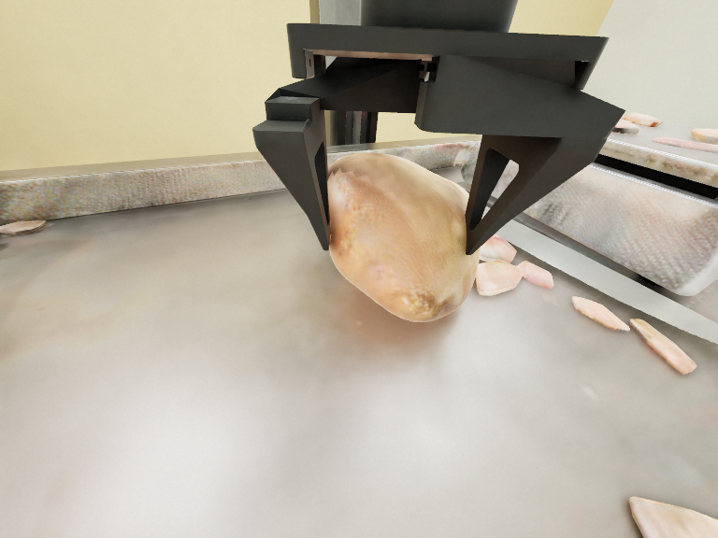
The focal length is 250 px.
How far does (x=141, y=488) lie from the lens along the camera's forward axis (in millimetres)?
114

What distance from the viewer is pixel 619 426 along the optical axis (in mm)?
147

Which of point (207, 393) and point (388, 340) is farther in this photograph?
point (388, 340)

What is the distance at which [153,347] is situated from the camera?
166mm

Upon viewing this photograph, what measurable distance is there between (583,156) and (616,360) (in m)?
0.172

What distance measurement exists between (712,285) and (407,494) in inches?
14.72

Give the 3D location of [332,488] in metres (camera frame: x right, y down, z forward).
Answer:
(-0.013, 0.106, 0.118)

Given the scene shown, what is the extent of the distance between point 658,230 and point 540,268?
9.7 centimetres

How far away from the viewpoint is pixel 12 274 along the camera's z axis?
0.207 metres

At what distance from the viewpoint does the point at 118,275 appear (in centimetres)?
21.4

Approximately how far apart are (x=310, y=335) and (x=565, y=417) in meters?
0.167

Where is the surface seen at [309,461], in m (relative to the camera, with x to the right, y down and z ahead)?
(-0.025, 0.098, 0.126)

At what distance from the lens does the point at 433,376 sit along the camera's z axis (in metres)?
0.163

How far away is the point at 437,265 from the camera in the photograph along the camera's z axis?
0.453 ft

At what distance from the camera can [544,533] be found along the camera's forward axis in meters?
0.111

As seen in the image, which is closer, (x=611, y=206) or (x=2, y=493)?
(x=2, y=493)

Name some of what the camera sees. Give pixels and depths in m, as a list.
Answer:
- black handled knife (537, 245): 0.266 m

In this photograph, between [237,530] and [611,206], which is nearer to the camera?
[237,530]
